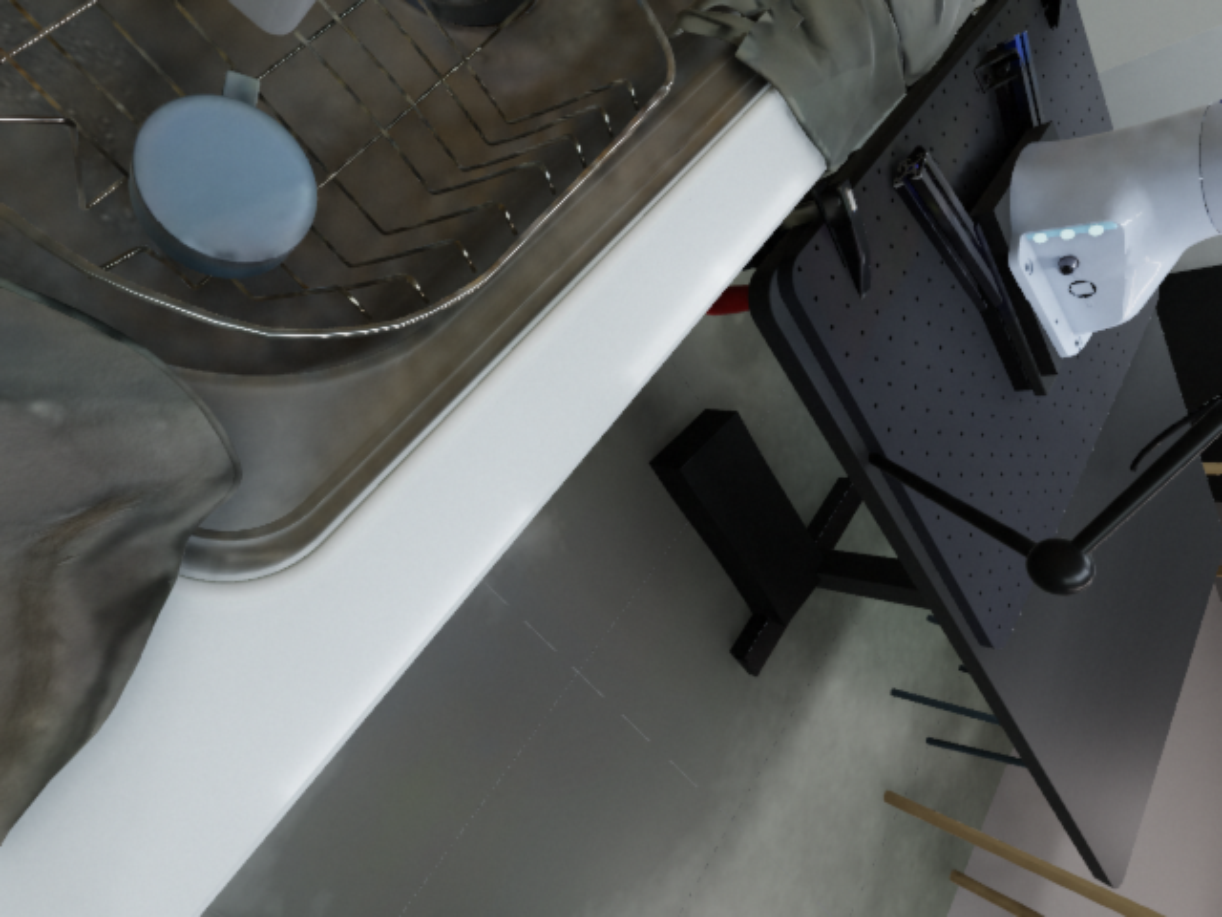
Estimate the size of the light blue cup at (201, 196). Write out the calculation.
Physical span ≈ 7.9 cm
Endpoints: (145, 232), (293, 138)
Span in the image = √((293 - 145)² + (232 - 138)²) = 175 px
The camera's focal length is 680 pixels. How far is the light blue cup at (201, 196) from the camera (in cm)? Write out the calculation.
Depth = focal length · physical span / span in the image = 680 · 7.9 / 175 = 30.7 cm
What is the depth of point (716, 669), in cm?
152.5
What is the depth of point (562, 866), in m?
1.298
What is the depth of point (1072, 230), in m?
0.622
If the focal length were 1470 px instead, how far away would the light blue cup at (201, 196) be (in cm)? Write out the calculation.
Depth = focal length · physical span / span in the image = 1470 · 7.9 / 175 = 66.4 cm
